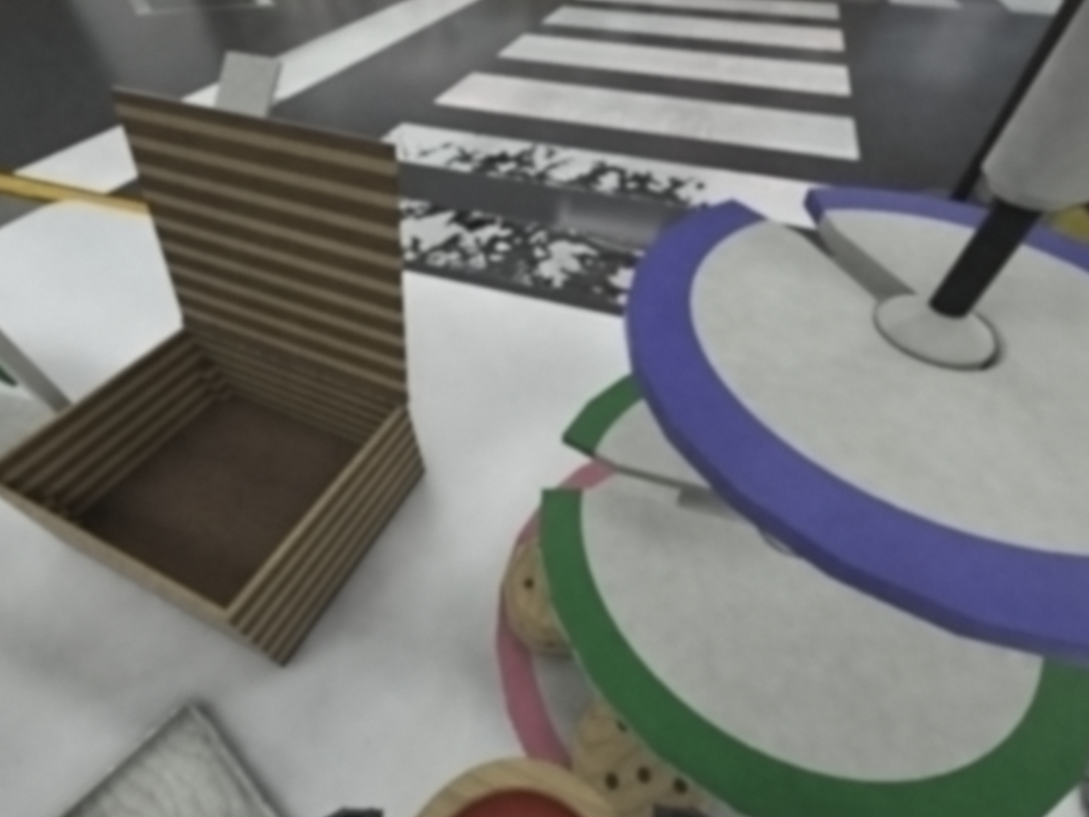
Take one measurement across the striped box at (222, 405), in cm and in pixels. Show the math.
True size ≈ 24.6 cm
Opposite edges: (154, 593), (323, 128)
Size in the image = sqrt((323 - 154)^2 + (593 - 128)^2) = 495 px
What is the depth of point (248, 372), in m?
0.396
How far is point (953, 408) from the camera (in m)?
0.104
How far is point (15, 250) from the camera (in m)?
0.599
